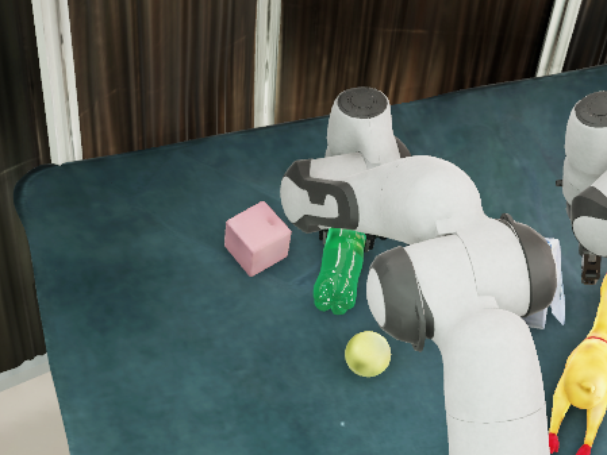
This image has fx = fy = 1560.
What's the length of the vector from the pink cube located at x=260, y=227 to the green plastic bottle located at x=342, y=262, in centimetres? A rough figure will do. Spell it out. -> Thirteen centimetres.
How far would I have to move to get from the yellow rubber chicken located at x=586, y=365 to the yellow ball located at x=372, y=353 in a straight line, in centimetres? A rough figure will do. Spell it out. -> Thirty-one centimetres.
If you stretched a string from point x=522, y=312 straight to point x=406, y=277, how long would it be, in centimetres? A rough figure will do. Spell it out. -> Fifteen centimetres.
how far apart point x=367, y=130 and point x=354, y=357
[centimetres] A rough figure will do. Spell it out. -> Thirty-five centimetres.
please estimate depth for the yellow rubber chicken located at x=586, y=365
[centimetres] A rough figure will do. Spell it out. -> Two hundred twenty-five centimetres.
